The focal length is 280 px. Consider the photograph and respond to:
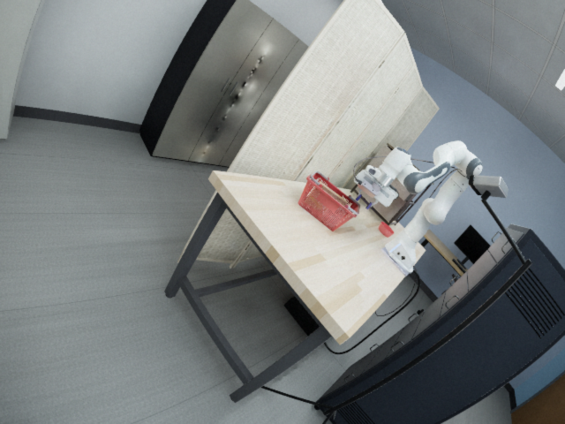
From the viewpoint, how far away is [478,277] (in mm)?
910

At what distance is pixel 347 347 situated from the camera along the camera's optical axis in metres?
1.869

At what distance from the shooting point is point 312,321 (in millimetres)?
1771

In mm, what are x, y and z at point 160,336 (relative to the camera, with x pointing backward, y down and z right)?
(-1164, 596, -588)

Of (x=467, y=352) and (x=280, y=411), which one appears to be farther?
(x=280, y=411)

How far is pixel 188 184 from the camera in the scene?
2369 mm

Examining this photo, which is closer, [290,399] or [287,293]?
[290,399]

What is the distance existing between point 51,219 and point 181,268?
0.854 meters

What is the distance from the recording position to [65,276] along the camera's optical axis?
3.442 feet

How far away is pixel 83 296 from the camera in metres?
1.045

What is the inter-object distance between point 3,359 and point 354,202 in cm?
172.8

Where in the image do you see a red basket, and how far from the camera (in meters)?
(355, 207), 1.341 meters

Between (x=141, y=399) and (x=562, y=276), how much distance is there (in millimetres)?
1709

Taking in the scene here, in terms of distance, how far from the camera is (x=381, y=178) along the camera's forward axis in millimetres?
1136

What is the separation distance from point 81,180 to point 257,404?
1.762 m

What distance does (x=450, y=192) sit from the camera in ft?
4.168

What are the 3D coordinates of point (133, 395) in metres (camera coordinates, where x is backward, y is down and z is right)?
(-0.857, 0.749, -0.608)

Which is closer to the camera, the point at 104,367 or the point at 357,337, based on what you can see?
the point at 104,367
